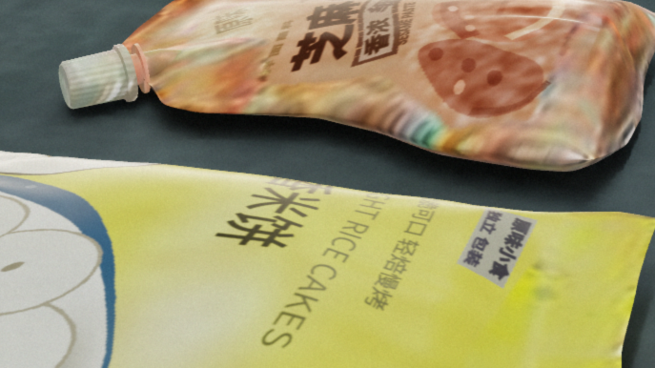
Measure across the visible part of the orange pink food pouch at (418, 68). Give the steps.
Physical span ≈ 18.8 cm
Endpoints: (124, 41), (643, 90)
Span in the image = √((643 - 124)² + (90 - 41)²) = 521 px
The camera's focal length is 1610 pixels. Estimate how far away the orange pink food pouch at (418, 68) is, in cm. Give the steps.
Distance from the camera = focal length · physical span / span in the image = 1610 · 18.8 / 521 = 58.1 cm
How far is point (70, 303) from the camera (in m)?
0.370
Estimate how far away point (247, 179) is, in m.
0.430
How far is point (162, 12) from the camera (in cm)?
59.2
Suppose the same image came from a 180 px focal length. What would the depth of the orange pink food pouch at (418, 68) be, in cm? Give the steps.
Distance from the camera = focal length · physical span / span in the image = 180 · 18.8 / 521 = 6.5 cm
